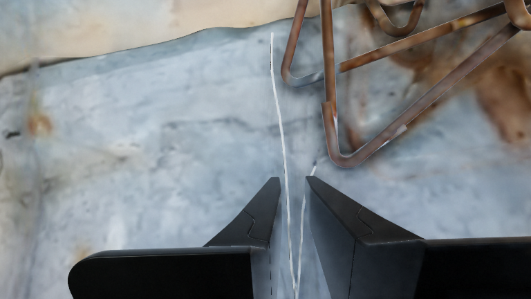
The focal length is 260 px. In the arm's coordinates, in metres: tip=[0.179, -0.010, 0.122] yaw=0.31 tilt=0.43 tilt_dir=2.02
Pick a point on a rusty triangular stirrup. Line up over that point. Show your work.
Rusty triangular stirrup: pixel (332, 122)
Spot straight below the gripper: (290, 182)
Offset right in the picture ≈ 0.021 m
Offset up in the picture ≈ 0.030 m
Picture right, in the arm's axes = (cos(yaw), sin(yaw)) = (cos(0.31), sin(0.31)) = (0.952, 0.305)
Picture up, in the arm's axes = (-sin(yaw), cos(yaw)) = (-0.305, 0.952)
Move = offset right × picture right + offset up × picture up = 0.021 × (0.952, 0.305) + 0.030 × (-0.305, 0.952) = (0.011, 0.035) m
New position = tip + move = (0.179, -0.010) + (0.011, 0.035) = (0.190, 0.025) m
Length of the move = √(0.011² + 0.035²) = 0.037 m
Lined up before the move (within 0.02 m)? 0.037 ≥ 0.02, so no
